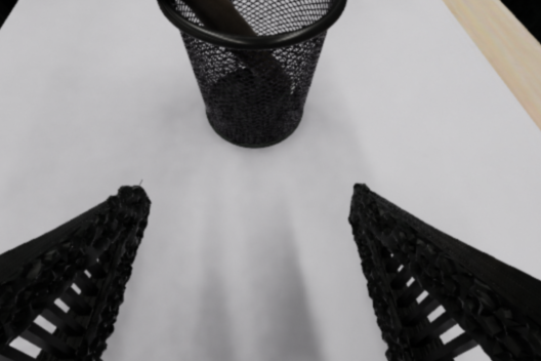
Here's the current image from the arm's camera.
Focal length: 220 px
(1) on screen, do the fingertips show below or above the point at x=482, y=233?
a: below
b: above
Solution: b
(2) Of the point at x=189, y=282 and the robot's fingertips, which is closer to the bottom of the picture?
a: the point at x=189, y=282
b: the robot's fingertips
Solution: a
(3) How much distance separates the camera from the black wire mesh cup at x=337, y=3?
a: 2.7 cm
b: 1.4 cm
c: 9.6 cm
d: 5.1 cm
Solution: c
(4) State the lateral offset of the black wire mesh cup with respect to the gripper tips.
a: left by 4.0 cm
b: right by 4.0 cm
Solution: b
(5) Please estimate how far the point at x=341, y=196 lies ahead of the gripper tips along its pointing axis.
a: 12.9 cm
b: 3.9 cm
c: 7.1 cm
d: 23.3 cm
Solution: b
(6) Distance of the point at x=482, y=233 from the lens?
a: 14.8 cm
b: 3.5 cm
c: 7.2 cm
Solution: a
